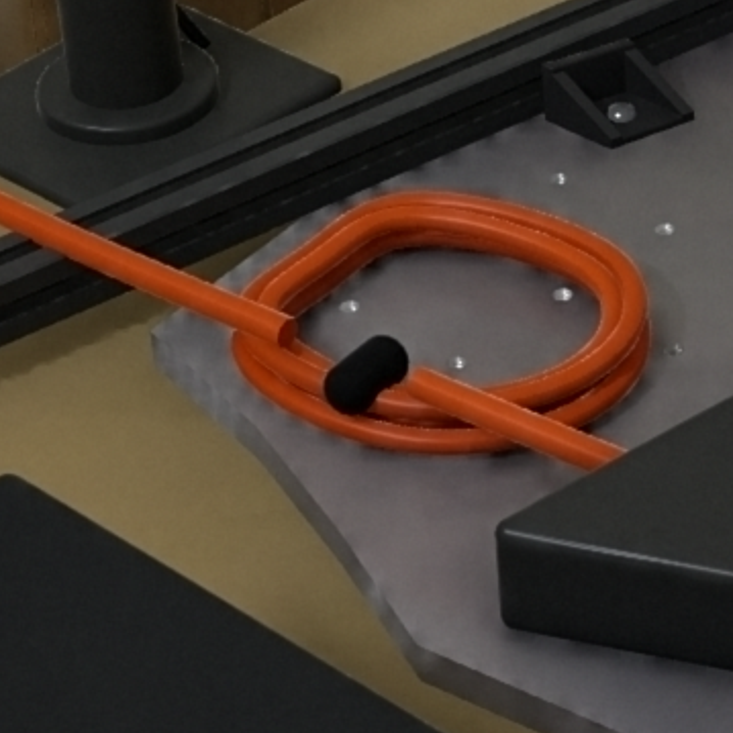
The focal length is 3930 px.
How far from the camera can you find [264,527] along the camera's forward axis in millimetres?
987

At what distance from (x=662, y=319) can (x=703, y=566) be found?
0.145m

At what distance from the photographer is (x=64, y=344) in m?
1.061

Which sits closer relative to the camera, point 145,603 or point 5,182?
point 145,603

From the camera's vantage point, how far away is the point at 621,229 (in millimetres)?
1064

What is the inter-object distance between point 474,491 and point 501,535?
0.207 feet

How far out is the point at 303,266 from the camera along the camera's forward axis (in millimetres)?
1034

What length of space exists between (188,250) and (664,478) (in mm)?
192

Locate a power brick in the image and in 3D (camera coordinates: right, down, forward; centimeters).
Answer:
[638, 556], at (6.2, 4.4, 90.0)

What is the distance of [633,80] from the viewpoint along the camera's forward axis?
1111mm

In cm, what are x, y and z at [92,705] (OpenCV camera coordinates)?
(-5.6, 6.9, 79.9)

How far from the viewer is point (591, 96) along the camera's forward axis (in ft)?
3.645

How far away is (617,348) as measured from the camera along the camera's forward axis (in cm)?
99.4

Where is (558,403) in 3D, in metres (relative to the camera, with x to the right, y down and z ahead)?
(0.048, 0.009, 0.990)

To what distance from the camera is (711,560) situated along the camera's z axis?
895 mm

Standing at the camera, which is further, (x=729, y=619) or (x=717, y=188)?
(x=717, y=188)

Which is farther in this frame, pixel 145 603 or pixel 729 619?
pixel 729 619

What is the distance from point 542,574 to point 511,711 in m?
0.033
